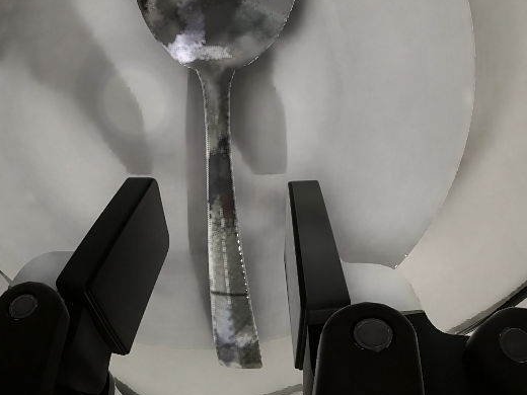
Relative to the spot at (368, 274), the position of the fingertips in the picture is higher.
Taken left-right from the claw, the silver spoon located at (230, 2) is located 2 millimeters to the right.
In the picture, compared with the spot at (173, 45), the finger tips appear lower.
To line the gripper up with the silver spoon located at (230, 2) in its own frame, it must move 48 millimeters up.
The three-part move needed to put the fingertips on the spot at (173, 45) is 10 millimeters to the left, 39 millimeters up and 7 millimeters forward.
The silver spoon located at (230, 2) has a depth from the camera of 69 millimeters.
